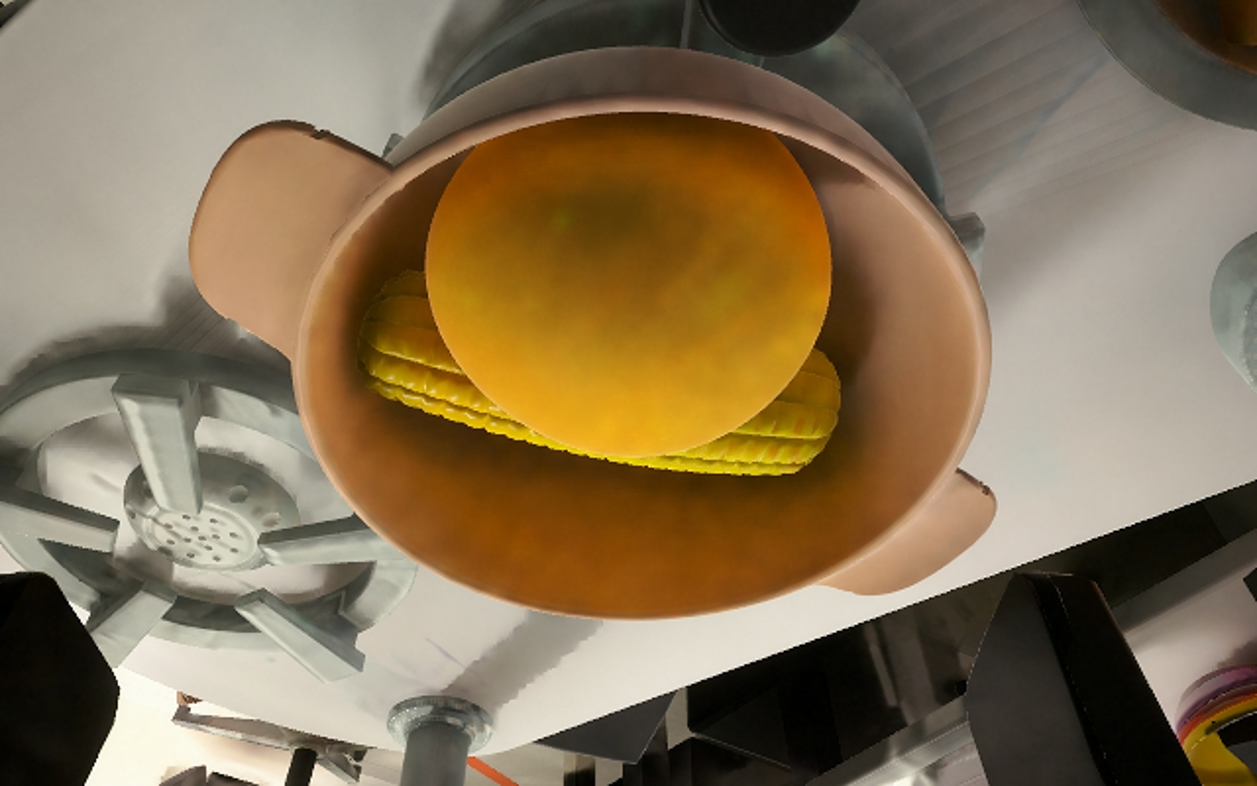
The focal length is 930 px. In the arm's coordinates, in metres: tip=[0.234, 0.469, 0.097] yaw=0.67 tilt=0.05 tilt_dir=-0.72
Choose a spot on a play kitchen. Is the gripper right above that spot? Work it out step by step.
Play kitchen: at (218, 525)
Going straight down, the gripper lands at: (560, 297)
Gap right in the image ~ -0.114 m
Gap up in the image ~ -0.143 m
Image right, in the arm's axes = (cos(yaw), sin(yaw)) = (cos(0.67), sin(0.67)) = (0.784, 0.621)
Image up, in the arm's axes = (-sin(yaw), cos(yaw)) = (-0.621, 0.784)
Move = gap right * image right + gap up * image up = -0.114 * (0.784, 0.621) + (-0.143) * (-0.621, 0.784) = (-0.001, -0.183) m
New position = tip + move = (0.234, 0.469) + (-0.001, -0.183) = (0.233, 0.286) m
Length of the move = sqrt((-0.001)**2 + (-0.183)**2) = 0.183 m
Lined up (within 0.02 m)? 0.183 >= 0.02, so no
